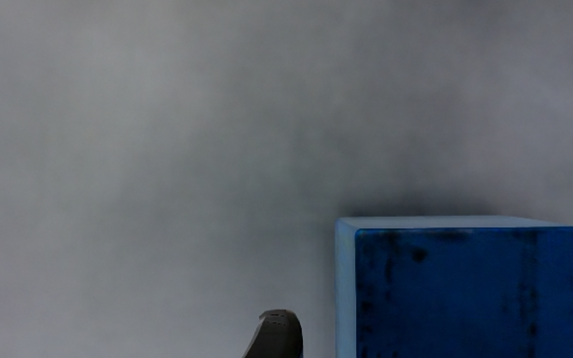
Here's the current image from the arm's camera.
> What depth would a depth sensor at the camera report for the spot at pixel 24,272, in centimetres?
About 18.6 centimetres
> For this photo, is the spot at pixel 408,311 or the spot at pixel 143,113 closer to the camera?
The spot at pixel 408,311
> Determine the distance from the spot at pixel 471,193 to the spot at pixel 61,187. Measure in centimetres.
About 11.9 centimetres
